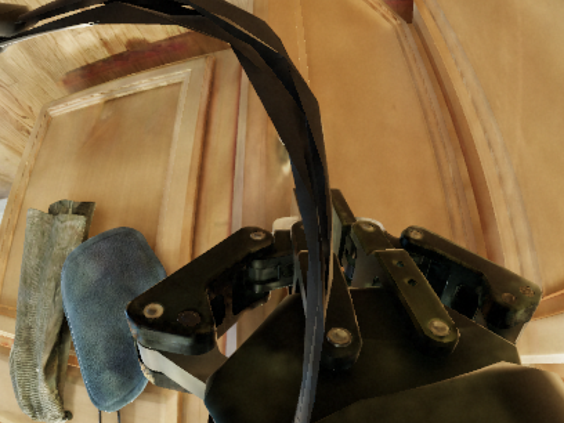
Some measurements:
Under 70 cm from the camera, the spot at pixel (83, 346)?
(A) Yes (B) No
A
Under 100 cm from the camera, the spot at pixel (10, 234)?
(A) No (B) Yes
B
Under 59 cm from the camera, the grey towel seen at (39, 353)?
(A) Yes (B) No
A
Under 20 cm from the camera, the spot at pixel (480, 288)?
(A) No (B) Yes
B
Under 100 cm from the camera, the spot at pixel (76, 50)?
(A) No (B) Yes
B
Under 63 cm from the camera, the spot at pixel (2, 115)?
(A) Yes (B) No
B
